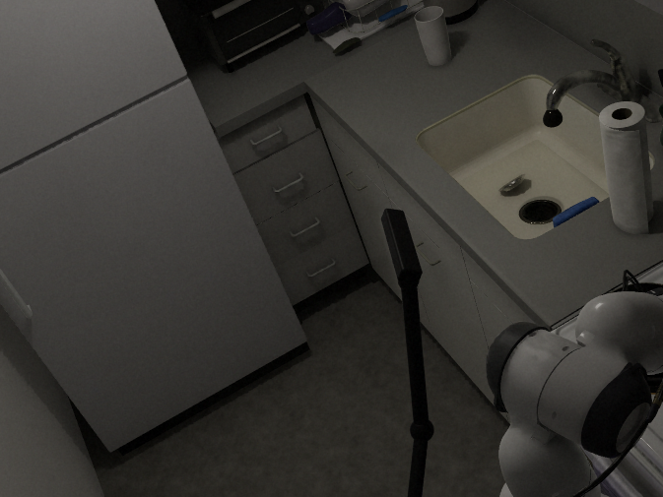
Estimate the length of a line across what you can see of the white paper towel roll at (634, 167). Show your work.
Actual span ≈ 9.1 cm
Edges: (606, 170), (650, 166)
Span in pixels = √((650 − 606)² + (170 − 166)²) = 44 px
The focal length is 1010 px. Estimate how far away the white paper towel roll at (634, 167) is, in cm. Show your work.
Distance from the camera = focal length × actual span ÷ span in pixels = 1010 × 9.1 ÷ 44 = 208.9 cm
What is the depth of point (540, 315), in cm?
212.1
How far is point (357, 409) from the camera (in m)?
3.280
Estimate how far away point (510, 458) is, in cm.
126.3
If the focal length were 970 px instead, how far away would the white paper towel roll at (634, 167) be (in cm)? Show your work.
Distance from the camera = focal length × actual span ÷ span in pixels = 970 × 9.1 ÷ 44 = 200.6 cm
